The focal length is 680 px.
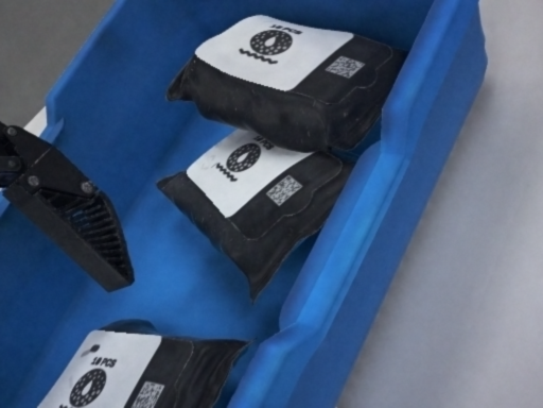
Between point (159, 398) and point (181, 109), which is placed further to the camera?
point (181, 109)

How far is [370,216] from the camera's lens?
0.734ft

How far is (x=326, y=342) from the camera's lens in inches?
9.48

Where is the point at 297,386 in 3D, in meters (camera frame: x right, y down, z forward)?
(0.009, 0.062, 0.230)

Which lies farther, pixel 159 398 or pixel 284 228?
pixel 284 228

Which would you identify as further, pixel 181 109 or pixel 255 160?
pixel 181 109

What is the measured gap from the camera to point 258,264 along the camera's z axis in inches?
11.20

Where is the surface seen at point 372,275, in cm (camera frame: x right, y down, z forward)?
(3.9, 2.7, 26.1)

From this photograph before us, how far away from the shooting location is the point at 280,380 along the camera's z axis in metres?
0.197

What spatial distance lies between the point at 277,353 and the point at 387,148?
0.083 metres

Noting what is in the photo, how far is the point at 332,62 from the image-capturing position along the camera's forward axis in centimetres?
32.2

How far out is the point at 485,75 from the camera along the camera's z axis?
32.9 centimetres

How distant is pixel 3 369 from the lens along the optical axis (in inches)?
14.44

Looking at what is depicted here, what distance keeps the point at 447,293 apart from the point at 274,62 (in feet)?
0.452

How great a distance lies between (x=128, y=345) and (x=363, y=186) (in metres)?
0.133

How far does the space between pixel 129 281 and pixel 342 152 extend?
115 mm

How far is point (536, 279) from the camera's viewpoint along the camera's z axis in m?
0.257
